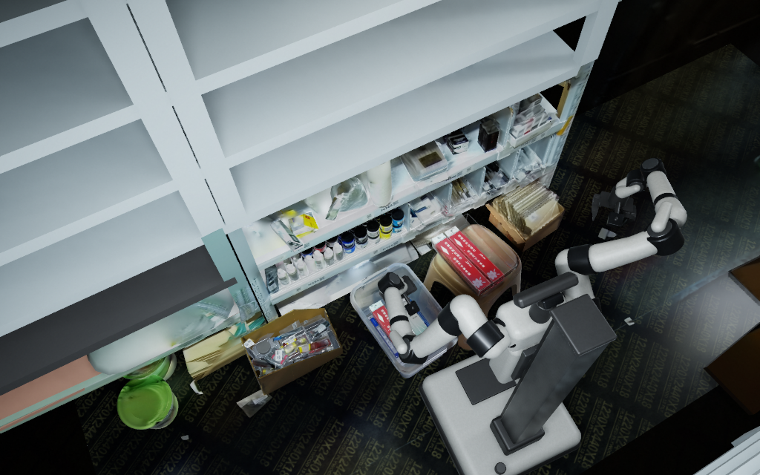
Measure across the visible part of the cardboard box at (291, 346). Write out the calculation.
Physical size ≈ 28.0 cm
Endpoints: (276, 319), (306, 374)
Size in the image = √((306 - 276)² + (374 - 319)²) = 63 px
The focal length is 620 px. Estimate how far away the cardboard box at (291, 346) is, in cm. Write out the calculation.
Depth = focal length × physical size / size in the image = 620 × 28.0 / 63 = 275.6 cm
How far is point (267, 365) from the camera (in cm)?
262.4
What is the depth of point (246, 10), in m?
1.620
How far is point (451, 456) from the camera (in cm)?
241.9
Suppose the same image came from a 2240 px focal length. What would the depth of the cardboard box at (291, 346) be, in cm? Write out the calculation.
Depth = focal length × physical size / size in the image = 2240 × 28.0 / 63 = 995.6 cm
